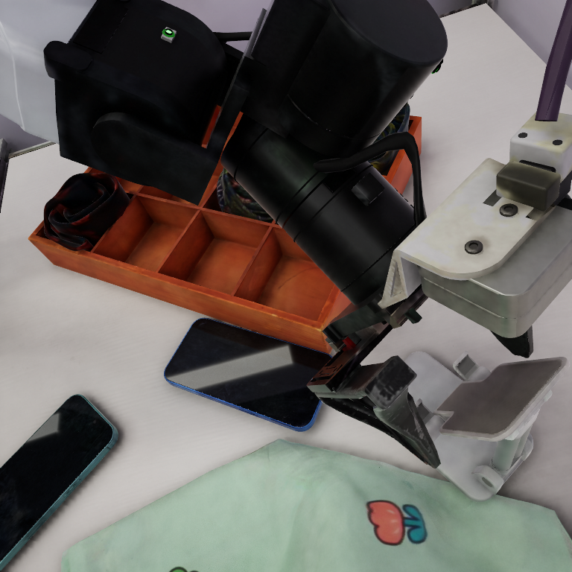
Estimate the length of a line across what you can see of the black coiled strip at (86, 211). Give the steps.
True span ≈ 6.6 cm
Edges: (60, 188), (107, 229)
Apparent span = √((107 - 60)² + (229 - 188)²) = 62 px
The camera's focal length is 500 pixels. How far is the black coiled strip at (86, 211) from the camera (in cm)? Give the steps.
Distance from the camera = focal length × true span / apparent span = 500 × 6.6 / 62 = 53.2 cm
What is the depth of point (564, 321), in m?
0.414
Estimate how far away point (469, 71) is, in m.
0.612
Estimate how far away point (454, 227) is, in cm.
17.1
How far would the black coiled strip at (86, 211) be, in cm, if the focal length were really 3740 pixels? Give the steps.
Distance from the camera = focal length × true span / apparent span = 3740 × 6.6 / 62 = 398.1 cm
